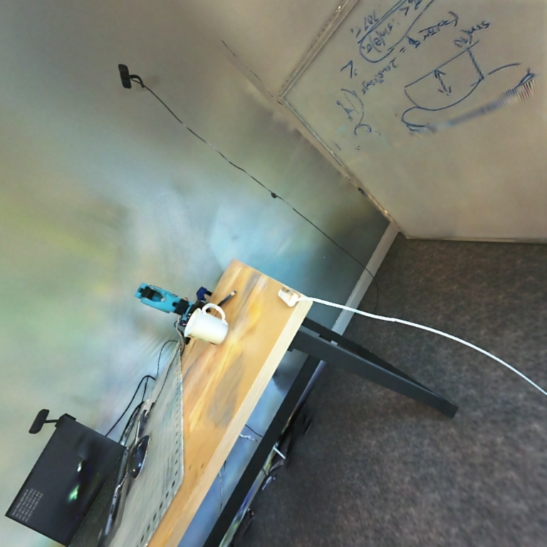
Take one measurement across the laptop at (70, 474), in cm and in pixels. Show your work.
True size ≈ 41.9 cm
Edges: (52, 539), (84, 425)
Size in pixels = √((84 - 52)² + (539 - 425)²) = 118 px
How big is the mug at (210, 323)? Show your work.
True size ≈ 11.7 cm
Edges: (190, 317), (228, 329)
Size in pixels = √((228 - 190)² + (329 - 317)²) = 40 px
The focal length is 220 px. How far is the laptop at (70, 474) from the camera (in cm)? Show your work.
Depth = focal length × true size / size in pixels = 220 × 41.9 / 118 = 78.1 cm
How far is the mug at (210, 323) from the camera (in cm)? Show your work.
Depth = focal length × true size / size in pixels = 220 × 11.7 / 40 = 64.3 cm
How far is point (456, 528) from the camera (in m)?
0.699
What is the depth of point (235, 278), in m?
0.800
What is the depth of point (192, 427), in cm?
52.1
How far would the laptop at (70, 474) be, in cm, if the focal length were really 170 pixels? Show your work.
Depth = focal length × true size / size in pixels = 170 × 41.9 / 118 = 60.4 cm
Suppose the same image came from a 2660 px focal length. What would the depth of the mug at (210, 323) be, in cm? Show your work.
Depth = focal length × true size / size in pixels = 2660 × 11.7 / 40 = 778.0 cm
